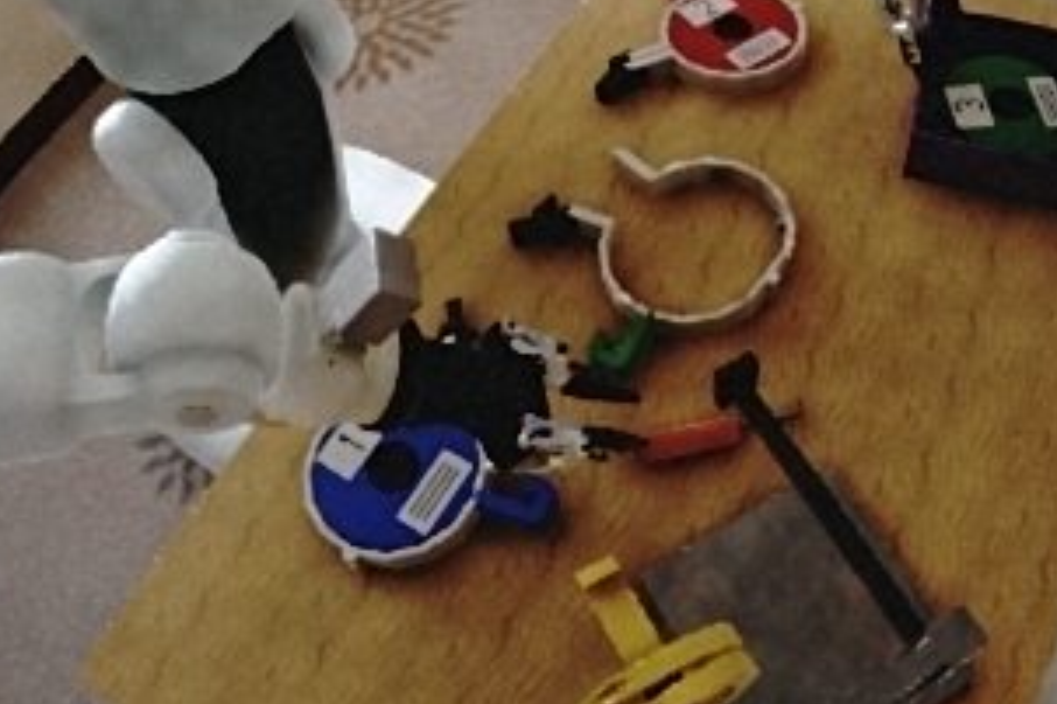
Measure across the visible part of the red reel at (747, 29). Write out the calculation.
Real size: about 12.3 cm
Opposite edges: (669, 29), (797, 29)
Apparent size = 797 - 669 = 128 px
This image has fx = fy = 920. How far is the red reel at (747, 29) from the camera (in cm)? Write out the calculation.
Depth = focal length * real size / apparent size = 920 * 12.3 / 128 = 88.4 cm
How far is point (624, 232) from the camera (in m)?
0.759
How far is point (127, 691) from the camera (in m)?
0.604
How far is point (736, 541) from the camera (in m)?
0.582
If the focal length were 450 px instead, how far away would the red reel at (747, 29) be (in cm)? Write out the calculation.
Depth = focal length * real size / apparent size = 450 * 12.3 / 128 = 43.2 cm
